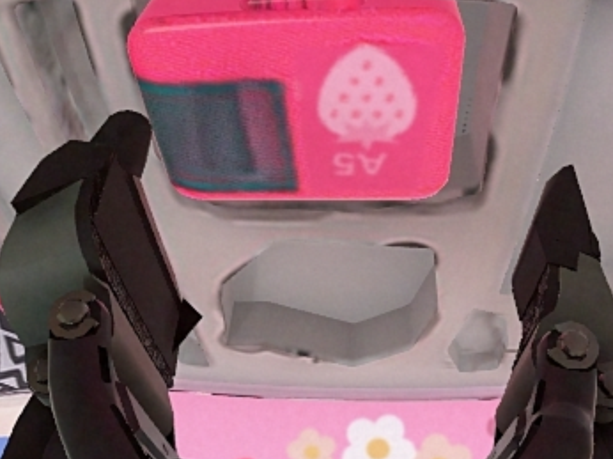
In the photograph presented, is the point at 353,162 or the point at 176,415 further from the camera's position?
the point at 176,415

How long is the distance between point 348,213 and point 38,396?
0.112 meters

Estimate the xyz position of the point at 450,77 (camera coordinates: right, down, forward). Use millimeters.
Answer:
(35, -37, 130)

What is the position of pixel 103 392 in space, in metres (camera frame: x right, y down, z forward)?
(-0.028, 0.022, 0.072)

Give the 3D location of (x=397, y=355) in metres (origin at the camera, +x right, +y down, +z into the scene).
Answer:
(0.040, 0.056, 0.244)

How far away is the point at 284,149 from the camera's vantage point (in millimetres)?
153

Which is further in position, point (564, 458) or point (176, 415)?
point (176, 415)

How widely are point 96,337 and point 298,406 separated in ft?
0.689

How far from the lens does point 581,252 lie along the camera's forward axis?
0.101 metres

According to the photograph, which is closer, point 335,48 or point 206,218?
point 335,48

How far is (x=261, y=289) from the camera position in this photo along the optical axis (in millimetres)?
255

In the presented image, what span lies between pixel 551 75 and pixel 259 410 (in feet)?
0.700

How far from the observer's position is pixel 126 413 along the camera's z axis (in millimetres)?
74

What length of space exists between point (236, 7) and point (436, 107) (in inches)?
2.19

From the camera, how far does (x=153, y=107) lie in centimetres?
14.5

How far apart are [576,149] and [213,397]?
208mm

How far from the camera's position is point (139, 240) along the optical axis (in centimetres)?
10.9

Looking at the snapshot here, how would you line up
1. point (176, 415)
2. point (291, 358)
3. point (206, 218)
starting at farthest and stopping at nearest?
point (176, 415), point (291, 358), point (206, 218)

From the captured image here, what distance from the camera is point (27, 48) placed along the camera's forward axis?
13.5 cm

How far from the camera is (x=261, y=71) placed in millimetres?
134

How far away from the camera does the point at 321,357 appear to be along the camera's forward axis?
0.253m

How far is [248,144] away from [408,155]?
0.144ft

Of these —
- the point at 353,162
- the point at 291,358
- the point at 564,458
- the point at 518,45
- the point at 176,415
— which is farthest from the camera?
the point at 176,415
